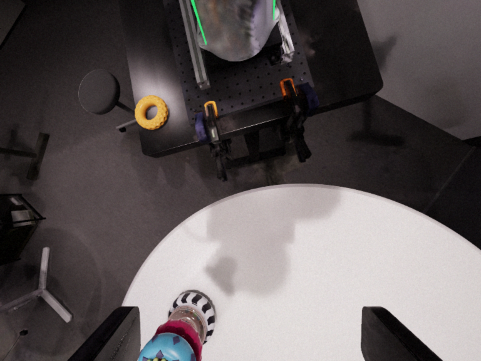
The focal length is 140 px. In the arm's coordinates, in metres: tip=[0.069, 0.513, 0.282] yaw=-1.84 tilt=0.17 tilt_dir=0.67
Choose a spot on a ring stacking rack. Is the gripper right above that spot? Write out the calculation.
Ring stacking rack: at (187, 297)
Spot straight below the gripper: (257, 211)
Error right in the image ≈ -0.149 m
Error up in the image ≈ -0.181 m
Image right, in the arm's axes = (cos(yaw), sin(yaw)) = (cos(-1.84), sin(-1.84)) = (-0.266, -0.964)
Image up, in the arm's axes = (-sin(yaw), cos(yaw)) = (0.964, -0.266)
Move = error right × image right + error up × image up = -0.149 × (-0.266, -0.964) + (-0.181) × (0.964, -0.266) = (-0.135, 0.192) m
Target = tip + move = (0.069, 0.513) + (-0.135, 0.192) = (-0.066, 0.705) m
Length of the move = √((-0.135)² + 0.192²) = 0.235 m
Lined up (within 0.02 m)? 0.235 ≥ 0.02, so no
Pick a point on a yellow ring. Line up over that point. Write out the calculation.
Yellow ring: at (155, 100)
Spot straight below the gripper: (257, 211)
Error right in the image ≈ -0.253 m
Error up in the image ≈ 0.276 m
Image right, in the arm's axes = (cos(yaw), sin(yaw)) = (cos(-1.84), sin(-1.84)) = (-0.266, -0.964)
Image up, in the arm's axes = (-sin(yaw), cos(yaw)) = (0.964, -0.266)
Move = error right × image right + error up × image up = -0.253 × (-0.266, -0.964) + 0.276 × (0.964, -0.266) = (0.333, 0.170) m
Target = tip + move = (0.069, 0.513) + (0.333, 0.170) = (0.402, 0.683) m
Length of the move = √(0.333² + 0.170²) = 0.374 m
Lined up before the move (within 0.02 m)? 0.374 ≥ 0.02, so no
